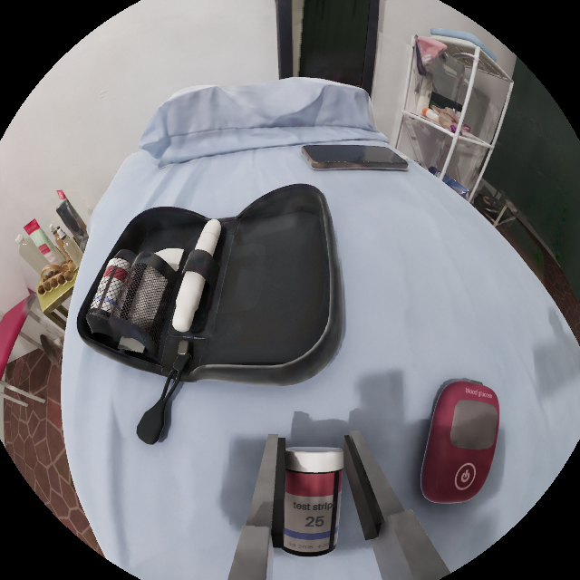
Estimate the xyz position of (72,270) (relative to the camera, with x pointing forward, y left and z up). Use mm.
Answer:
(432, 628, 56)

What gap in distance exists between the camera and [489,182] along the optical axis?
98.7 cm

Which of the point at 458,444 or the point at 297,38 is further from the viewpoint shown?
the point at 297,38

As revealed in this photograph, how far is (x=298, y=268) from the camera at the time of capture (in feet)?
0.509

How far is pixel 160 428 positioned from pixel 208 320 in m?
0.077

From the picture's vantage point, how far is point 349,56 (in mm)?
445

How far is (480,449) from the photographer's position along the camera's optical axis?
7.3 cm

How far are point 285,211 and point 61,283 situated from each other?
26.01 inches

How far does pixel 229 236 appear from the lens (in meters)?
0.190

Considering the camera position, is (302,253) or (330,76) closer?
(302,253)

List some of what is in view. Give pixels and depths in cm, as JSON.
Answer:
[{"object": "black phone", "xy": [369, 157], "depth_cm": 29.2}, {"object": "light blue pillow", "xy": [306, 101], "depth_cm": 32.7}, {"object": "dark red glucose meter", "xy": [455, 471], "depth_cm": 6.9}, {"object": "black kit case", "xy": [271, 301], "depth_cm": 14.3}]

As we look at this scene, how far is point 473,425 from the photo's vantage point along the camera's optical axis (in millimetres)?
83

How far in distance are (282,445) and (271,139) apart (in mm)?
415

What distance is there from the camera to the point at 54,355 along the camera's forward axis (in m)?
0.756

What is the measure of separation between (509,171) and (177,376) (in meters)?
1.839

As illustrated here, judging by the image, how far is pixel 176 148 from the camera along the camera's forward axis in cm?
29.8

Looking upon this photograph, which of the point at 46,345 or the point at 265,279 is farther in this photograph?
the point at 46,345

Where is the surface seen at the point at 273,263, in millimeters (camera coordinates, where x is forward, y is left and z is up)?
(161, 12, 19)
